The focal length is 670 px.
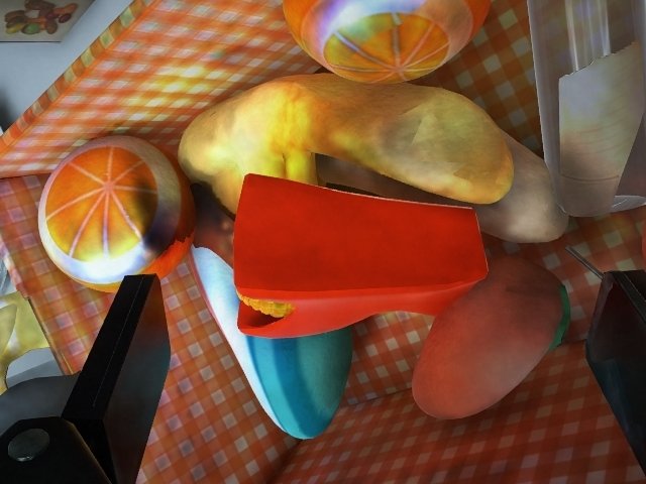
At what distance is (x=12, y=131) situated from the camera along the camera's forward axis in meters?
0.22

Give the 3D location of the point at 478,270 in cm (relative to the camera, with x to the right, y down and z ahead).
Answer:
(4.3, 0.8, 18.4)

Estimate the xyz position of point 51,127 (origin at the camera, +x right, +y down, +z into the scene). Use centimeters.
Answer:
(-9.1, -3.8, 22.6)

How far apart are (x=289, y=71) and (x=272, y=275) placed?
11.0cm

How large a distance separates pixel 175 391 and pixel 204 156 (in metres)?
0.10

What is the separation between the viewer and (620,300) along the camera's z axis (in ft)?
0.38

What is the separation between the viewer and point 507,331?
0.645 feet

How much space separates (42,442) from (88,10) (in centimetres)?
29.3

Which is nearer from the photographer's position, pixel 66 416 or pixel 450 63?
pixel 66 416

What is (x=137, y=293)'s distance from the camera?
0.12 meters

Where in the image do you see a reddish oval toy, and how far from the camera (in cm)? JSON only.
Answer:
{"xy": [480, 368], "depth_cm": 20.1}

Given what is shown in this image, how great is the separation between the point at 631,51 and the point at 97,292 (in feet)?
0.66

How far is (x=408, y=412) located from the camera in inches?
10.31

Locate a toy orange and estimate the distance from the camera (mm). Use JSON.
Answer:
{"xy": [127, 222], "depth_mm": 229}

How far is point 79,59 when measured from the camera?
0.20 meters

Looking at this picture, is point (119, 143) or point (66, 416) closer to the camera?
point (66, 416)

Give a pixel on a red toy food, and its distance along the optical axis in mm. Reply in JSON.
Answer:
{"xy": [363, 272], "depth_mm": 176}

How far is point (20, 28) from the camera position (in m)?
0.32

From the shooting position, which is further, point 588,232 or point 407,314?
point 407,314

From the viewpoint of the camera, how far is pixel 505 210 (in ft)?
0.66
